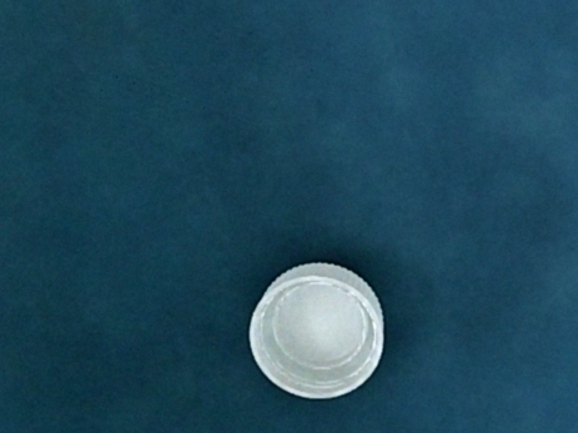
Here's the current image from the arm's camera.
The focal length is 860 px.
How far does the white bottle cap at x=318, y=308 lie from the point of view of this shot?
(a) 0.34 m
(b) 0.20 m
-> (b)
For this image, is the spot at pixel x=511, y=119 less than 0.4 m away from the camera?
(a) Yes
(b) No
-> (a)
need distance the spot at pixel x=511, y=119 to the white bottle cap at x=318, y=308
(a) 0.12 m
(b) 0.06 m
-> (b)
